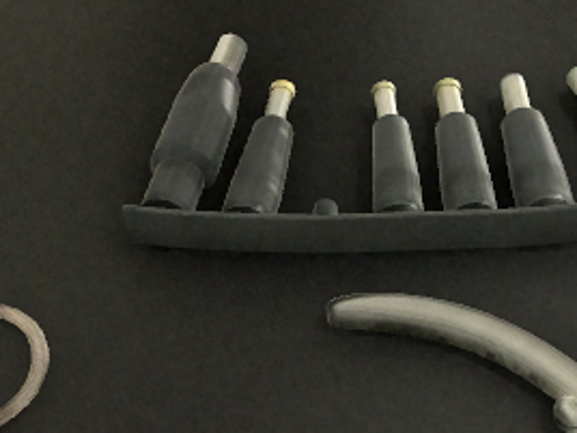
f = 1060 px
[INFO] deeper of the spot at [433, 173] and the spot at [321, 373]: the spot at [433, 173]
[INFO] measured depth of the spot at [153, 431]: 0.17 meters
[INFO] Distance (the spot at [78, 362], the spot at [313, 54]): 0.09 meters
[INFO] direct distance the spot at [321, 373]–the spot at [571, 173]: 0.07 meters
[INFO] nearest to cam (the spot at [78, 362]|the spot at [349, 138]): the spot at [78, 362]
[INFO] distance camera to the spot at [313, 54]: 0.24 meters
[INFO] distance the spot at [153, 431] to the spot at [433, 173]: 0.08 meters
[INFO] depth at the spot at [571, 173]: 0.20 meters
